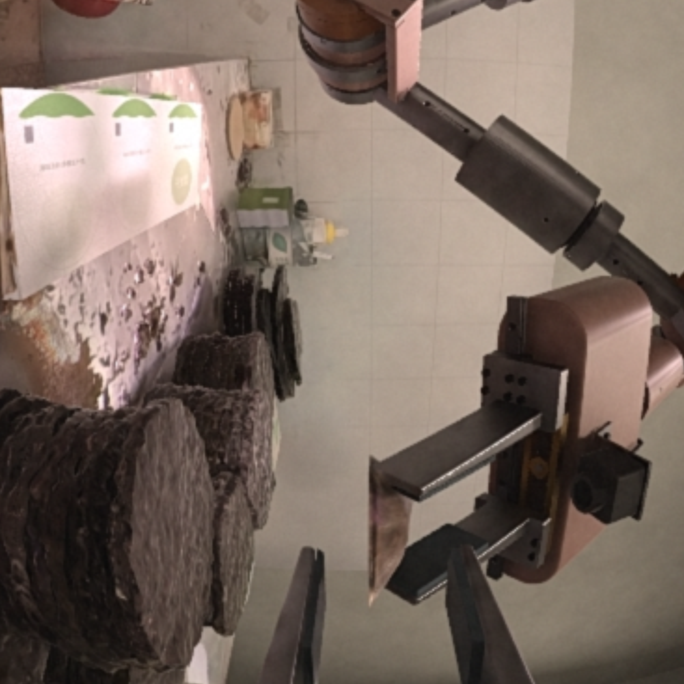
Determine whether the spot at [642, 306] is positioned farther from the camera than the spot at [166, 246]. Answer: no
How far from the camera would you say the spot at [79, 47] is (millimeters)? Reply in plain English. Answer: In this image, the depth of the spot at [79, 47] is roughly 1318 millimetres.
What's the range from the camera to the spot at [325, 325] (millimeters)? Reply in plain English. Answer: The camera's distance to the spot at [325, 325] comes out to 1728 millimetres.
